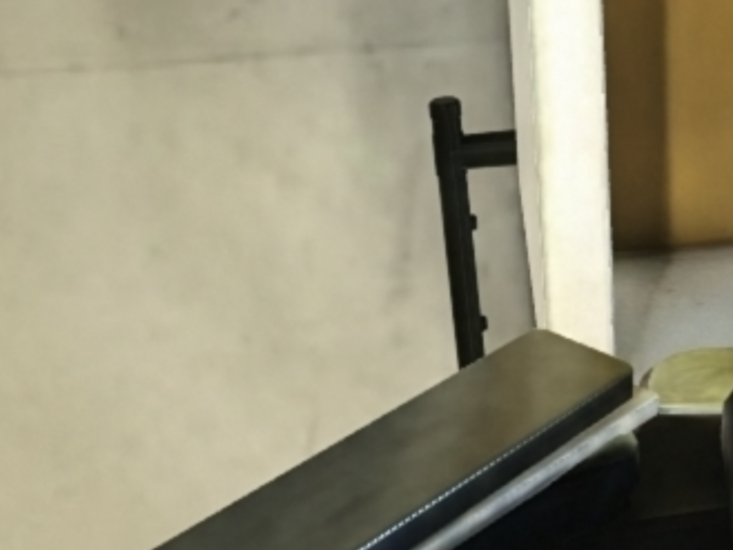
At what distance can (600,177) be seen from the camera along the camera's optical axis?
298mm

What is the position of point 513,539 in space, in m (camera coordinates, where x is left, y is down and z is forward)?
(-0.010, 0.017, 0.113)

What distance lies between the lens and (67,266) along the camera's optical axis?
0.927m

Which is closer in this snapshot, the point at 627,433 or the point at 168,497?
the point at 627,433

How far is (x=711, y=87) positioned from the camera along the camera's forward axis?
36.0 centimetres

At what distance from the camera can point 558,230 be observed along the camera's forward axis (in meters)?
0.302

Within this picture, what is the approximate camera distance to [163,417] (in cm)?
96.1

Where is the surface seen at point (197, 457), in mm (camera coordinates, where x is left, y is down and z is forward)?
(93, 100, 971)

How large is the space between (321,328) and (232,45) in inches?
6.45

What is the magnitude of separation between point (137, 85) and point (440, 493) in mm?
794

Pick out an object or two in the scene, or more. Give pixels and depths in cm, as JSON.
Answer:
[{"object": "black bar handle", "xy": [480, 152], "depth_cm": 71.0}]

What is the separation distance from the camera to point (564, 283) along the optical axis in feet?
1.006

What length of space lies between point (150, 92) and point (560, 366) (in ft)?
2.559

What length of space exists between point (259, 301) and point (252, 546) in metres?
0.830

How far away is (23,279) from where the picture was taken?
931mm

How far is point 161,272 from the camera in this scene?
0.926 meters

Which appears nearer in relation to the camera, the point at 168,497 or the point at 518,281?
the point at 518,281
